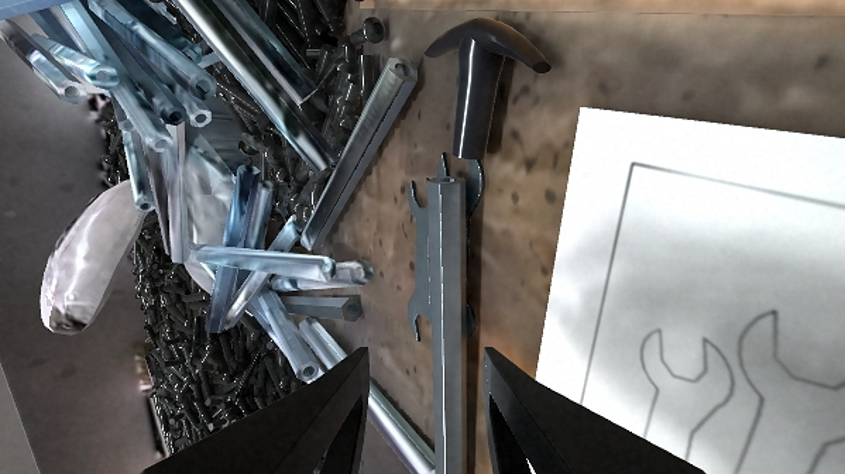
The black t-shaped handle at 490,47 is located 115 mm from the end effector's fingertips.
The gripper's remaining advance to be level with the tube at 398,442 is 107 mm.
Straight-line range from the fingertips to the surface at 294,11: 240 mm.
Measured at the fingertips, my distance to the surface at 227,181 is 366 mm.
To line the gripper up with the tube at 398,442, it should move 19 mm to the left and 140 mm down.
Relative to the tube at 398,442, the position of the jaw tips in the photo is higher.
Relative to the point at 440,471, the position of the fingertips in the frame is higher.
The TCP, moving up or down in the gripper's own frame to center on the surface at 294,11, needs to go 124 mm up.
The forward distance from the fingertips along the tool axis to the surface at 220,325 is 270 mm.
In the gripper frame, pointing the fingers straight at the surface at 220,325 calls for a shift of 211 mm to the left and 155 mm down.
